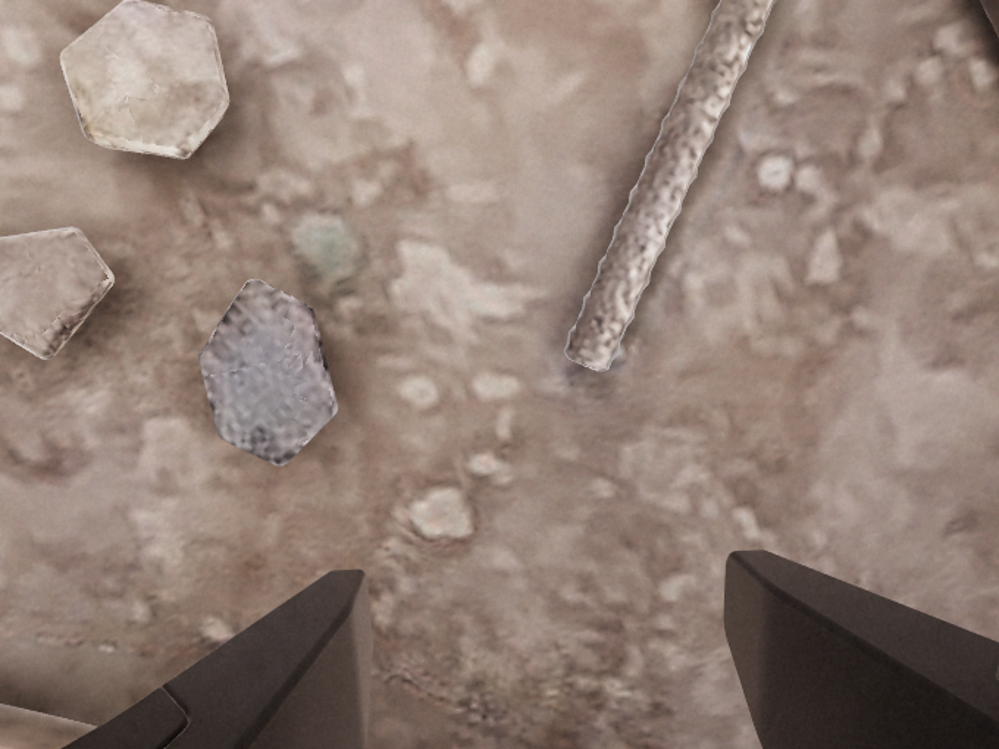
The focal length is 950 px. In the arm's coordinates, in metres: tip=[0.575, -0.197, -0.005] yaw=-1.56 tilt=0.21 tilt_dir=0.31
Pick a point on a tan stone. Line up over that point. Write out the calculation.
Tan stone: pixel (125, 91)
Spot straight below the gripper: (536, 491)
Error right in the picture ≈ -0.068 m
Error up in the picture ≈ 0.075 m
Picture right, in the arm's axes = (cos(yaw), sin(yaw)) = (cos(-1.56), sin(-1.56)) = (0.011, -1.000)
Picture up, in the arm's axes = (-sin(yaw), cos(yaw)) = (1.000, 0.011)
Move = error right · picture right + error up · picture up = -0.068 · (0.011, -1.000) + 0.075 · (1.000, 0.011) = (0.074, 0.069) m
New position = tip + move = (0.575, -0.197) + (0.074, 0.069) = (0.649, -0.128) m
Distance to move = √(0.074² + 0.069²) = 0.101 m
Lined up before the move (within 0.02 m)? 0.101 ≥ 0.02, so no
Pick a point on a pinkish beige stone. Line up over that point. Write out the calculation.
Pinkish beige stone: pixel (34, 282)
Spot straight below the gripper: (536, 491)
Error right in the picture ≈ -0.087 m
Error up in the picture ≈ 0.043 m
Picture right, in the arm's axes = (cos(yaw), sin(yaw)) = (cos(-1.56), sin(-1.56)) = (0.011, -1.000)
Picture up, in the arm's axes = (-sin(yaw), cos(yaw)) = (1.000, 0.011)
Move = error right · picture right + error up · picture up = -0.087 · (0.011, -1.000) + 0.043 · (1.000, 0.011) = (0.042, 0.087) m
New position = tip + move = (0.575, -0.197) + (0.042, 0.087) = (0.617, -0.110) m
Distance to move = √(0.042² + 0.087²) = 0.097 m
Lined up before the move (within 0.02 m)? 0.097 ≥ 0.02, so no
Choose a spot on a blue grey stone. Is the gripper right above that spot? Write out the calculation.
Blue grey stone: pixel (250, 360)
Spot straight below the gripper: (536, 491)
Error right in the picture ≈ -0.051 m
Error up in the picture ≈ 0.028 m
Picture right, in the arm's axes = (cos(yaw), sin(yaw)) = (cos(-1.56), sin(-1.56)) = (0.011, -1.000)
Picture up, in the arm's axes = (-sin(yaw), cos(yaw)) = (1.000, 0.011)
Move = error right · picture right + error up · picture up = -0.051 · (0.011, -1.000) + 0.028 · (1.000, 0.011) = (0.027, 0.051) m
New position = tip + move = (0.575, -0.197) + (0.027, 0.051) = (0.602, -0.146) m
Distance to move = √(0.027² + 0.051²) = 0.058 m
Lined up (within 0.02 m)? 0.058 ≥ 0.02, so no
